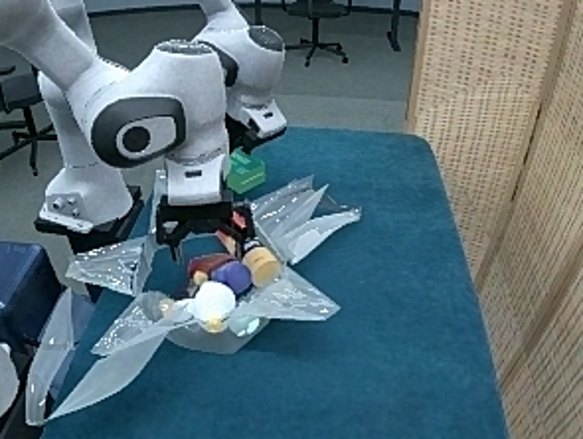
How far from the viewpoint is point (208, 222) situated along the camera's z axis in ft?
2.155

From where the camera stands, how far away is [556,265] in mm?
1088

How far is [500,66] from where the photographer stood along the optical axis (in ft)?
4.088

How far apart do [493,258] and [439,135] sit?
0.505 metres

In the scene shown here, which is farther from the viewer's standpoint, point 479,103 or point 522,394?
point 479,103

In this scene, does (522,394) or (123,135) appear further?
(522,394)

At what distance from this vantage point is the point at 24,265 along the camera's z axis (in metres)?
0.842

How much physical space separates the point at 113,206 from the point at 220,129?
0.487 meters

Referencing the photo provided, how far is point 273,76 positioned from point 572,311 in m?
0.858

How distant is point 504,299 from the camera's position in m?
1.436

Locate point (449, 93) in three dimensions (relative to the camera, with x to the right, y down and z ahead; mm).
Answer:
(489, -391, 1373)

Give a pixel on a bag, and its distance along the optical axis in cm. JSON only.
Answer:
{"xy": [285, 232], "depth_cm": 87.3}

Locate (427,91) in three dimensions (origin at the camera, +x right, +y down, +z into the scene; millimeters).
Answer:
(427, -402, 1403)

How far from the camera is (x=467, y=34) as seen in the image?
48.86 inches

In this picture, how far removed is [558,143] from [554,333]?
508 mm

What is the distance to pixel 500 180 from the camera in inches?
57.35

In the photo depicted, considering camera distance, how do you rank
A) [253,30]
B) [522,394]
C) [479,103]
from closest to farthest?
[253,30], [522,394], [479,103]

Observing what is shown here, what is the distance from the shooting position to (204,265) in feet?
2.767
